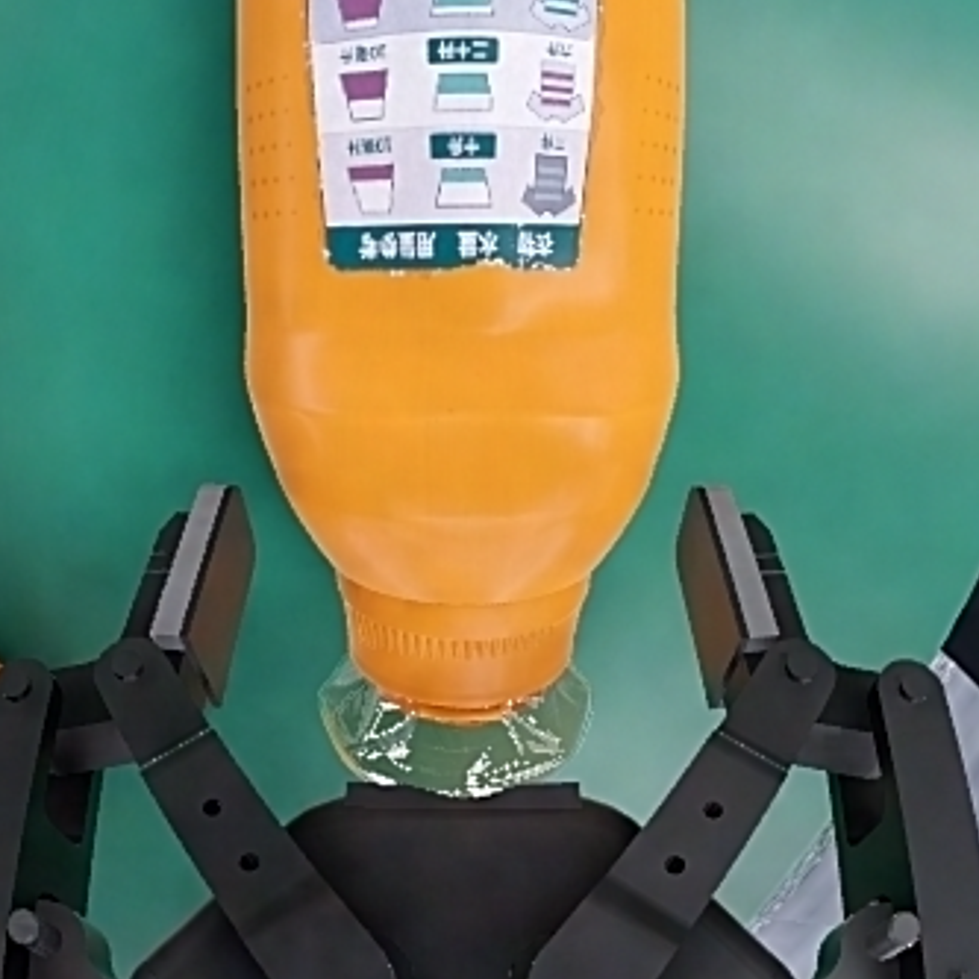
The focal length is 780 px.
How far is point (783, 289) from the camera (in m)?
0.18
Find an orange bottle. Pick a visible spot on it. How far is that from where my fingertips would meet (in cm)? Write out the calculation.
Where the fingertips would meet: at (465, 498), depth ≈ 15.2 cm
Orange bottle: at (530, 280), depth ≈ 12.3 cm
Ahead = object depth − fingertip depth = 12.3 − 15.2 = -2.9 cm
Right of the fingertips ≈ 1.1 cm
Down from the fingertips ≈ -3.9 cm
Straight-line distance = √(ahead² + right² + down²) = √((-2.9)² + 1.1² + (-3.9)²) = 5.0 cm
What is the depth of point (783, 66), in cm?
17.3
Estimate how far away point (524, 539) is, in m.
0.12
